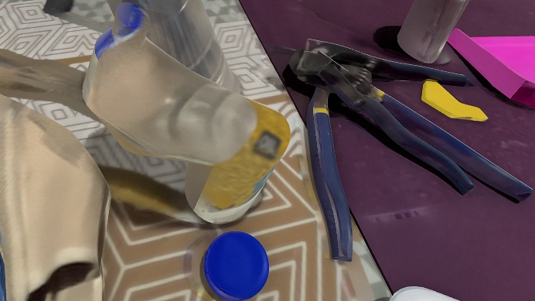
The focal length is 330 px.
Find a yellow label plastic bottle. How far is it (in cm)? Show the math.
Position in the image: (162, 121)
Endpoints: (92, 53), (265, 183)
Span in the image = sqrt((265 - 92)^2 + (183 - 53)^2) = 216 px
Real span ≈ 13.1 cm
Distance = focal length * real span / span in the image = 330 * 13.1 / 216 = 20.0 cm
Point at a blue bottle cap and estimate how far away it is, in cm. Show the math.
Position in the image: (240, 280)
Endpoints: (204, 266), (268, 266)
Span in the image = 268 - 204 = 64 px
Real span ≈ 4.2 cm
Distance = focal length * real span / span in the image = 330 * 4.2 / 64 = 21.7 cm
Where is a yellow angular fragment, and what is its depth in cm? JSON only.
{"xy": [437, 93], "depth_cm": 32.2}
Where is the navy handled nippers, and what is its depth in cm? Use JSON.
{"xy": [434, 155], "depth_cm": 26.3}
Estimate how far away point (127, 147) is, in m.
0.206
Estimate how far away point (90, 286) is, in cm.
20.4
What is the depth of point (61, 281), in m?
0.198
